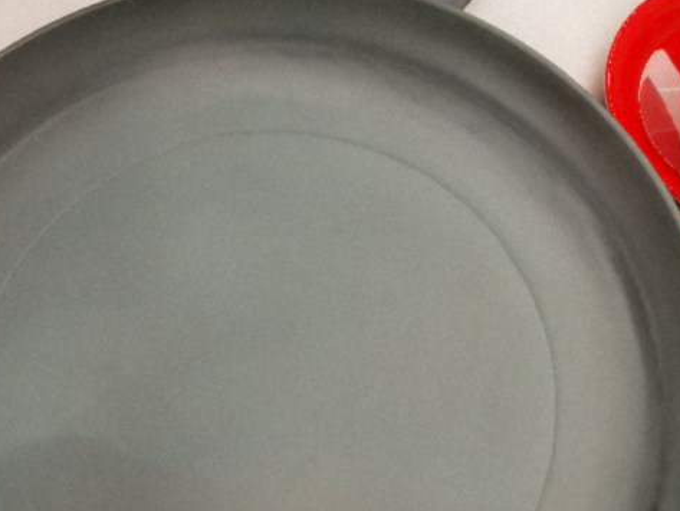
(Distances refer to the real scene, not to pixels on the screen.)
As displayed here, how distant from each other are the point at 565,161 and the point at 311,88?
0.085 metres

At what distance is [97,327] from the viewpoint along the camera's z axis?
0.325 meters

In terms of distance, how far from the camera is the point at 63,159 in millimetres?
349

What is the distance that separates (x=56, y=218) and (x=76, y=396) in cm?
5.9

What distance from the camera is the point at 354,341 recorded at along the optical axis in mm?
321

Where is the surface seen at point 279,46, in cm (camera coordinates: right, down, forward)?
(-2.0, -6.8, 35.8)

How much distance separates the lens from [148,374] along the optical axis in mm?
319

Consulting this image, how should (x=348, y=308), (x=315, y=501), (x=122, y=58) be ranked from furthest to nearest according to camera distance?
(x=122, y=58) > (x=348, y=308) > (x=315, y=501)

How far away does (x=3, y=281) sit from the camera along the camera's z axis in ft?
1.089

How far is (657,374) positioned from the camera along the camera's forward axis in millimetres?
311

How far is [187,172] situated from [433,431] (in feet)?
0.370

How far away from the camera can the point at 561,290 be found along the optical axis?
0.326 metres

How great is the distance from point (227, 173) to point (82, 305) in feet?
0.201

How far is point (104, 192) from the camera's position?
344mm

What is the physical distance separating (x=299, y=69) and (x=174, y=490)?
0.464 ft

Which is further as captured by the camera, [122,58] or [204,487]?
[122,58]

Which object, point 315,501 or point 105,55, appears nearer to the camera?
point 315,501

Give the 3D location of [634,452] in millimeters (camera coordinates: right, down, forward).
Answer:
(82, 55, 305)

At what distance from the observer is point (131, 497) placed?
304 millimetres

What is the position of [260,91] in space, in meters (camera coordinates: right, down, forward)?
(-0.026, -0.053, 0.357)

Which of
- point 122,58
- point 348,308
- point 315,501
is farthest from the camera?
point 122,58

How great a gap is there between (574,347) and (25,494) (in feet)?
0.532

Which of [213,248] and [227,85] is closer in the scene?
[213,248]
